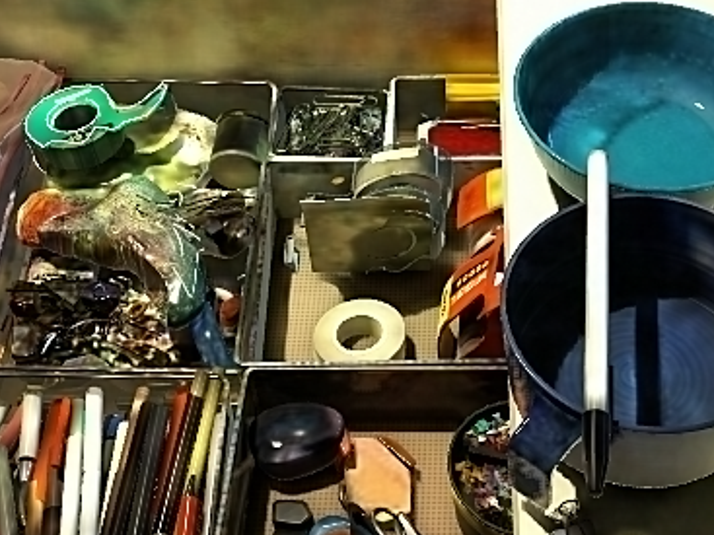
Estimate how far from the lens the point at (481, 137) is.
31.7 inches
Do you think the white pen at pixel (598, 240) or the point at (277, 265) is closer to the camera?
the white pen at pixel (598, 240)
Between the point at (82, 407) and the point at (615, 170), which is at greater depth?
the point at (82, 407)
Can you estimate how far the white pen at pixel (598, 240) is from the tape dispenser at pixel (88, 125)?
16.2 inches
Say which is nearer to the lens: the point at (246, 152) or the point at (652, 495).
the point at (652, 495)
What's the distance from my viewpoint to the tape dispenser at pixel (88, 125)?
30.9 inches
